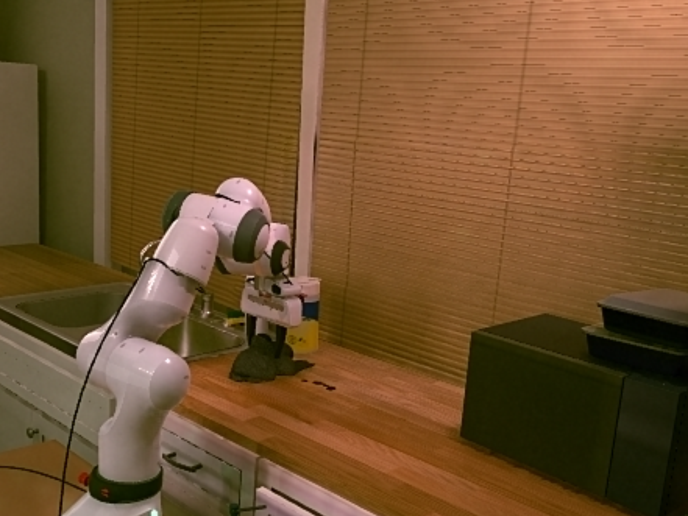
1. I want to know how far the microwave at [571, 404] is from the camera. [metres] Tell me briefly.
1.48 metres or so.
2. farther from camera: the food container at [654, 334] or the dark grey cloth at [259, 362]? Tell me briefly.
The dark grey cloth is more distant.
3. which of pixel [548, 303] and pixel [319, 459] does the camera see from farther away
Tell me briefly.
It would be pixel [548, 303].
